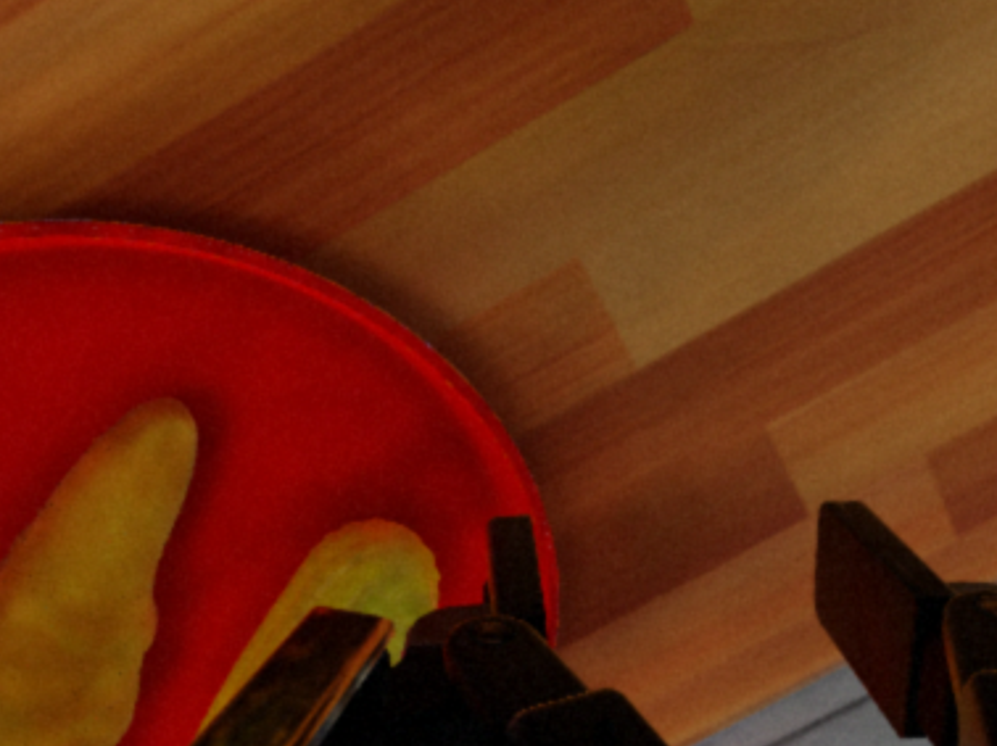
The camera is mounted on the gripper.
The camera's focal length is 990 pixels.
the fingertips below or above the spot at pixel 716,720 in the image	above
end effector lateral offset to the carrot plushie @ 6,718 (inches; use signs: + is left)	4.8
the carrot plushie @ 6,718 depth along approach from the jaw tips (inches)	0.3
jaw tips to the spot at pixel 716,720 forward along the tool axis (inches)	3.0
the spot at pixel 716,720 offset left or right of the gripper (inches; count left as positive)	-1.2
